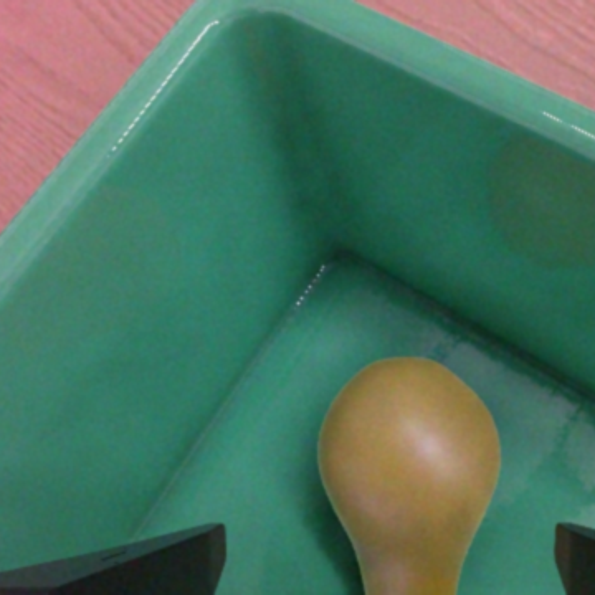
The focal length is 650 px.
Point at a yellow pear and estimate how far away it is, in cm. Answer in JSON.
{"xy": [409, 504], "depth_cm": 19.5}
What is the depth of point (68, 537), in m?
0.218
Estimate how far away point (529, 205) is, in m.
0.181
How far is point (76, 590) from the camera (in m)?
0.103
